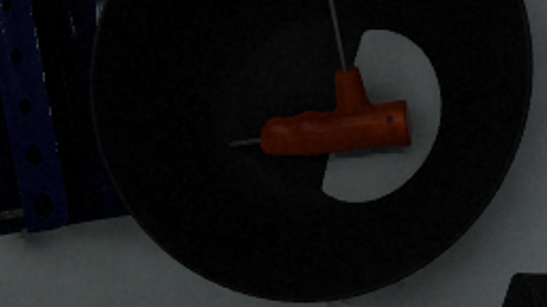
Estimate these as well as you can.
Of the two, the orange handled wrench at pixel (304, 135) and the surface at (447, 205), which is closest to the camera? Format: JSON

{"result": "surface at (447, 205)"}

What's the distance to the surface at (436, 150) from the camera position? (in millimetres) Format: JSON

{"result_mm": 232}

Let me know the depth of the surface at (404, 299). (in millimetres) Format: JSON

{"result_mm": 238}

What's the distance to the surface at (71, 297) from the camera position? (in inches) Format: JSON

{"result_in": 11.8}

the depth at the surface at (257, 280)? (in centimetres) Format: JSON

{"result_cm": 21.3}

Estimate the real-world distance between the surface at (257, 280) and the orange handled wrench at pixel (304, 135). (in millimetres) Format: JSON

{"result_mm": 73}

